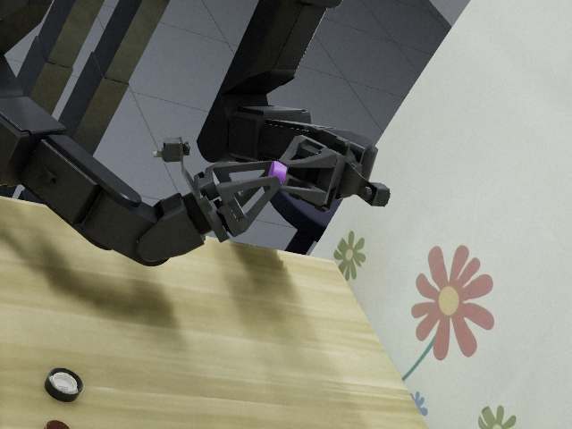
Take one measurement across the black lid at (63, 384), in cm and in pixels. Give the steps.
Physical span ≈ 4.2 cm
Endpoints: (47, 376), (79, 393)
Span in the image = sqrt((79 - 47)^2 + (393 - 376)^2) = 36 px
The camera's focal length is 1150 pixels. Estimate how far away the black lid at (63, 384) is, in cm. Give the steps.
Depth = focal length * physical span / span in the image = 1150 * 4.2 / 36 = 134.2 cm
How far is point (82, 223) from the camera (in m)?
1.460
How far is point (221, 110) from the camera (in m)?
1.813
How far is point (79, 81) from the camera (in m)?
1.816
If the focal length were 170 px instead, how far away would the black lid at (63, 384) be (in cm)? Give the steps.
Depth = focal length * physical span / span in the image = 170 * 4.2 / 36 = 19.8 cm
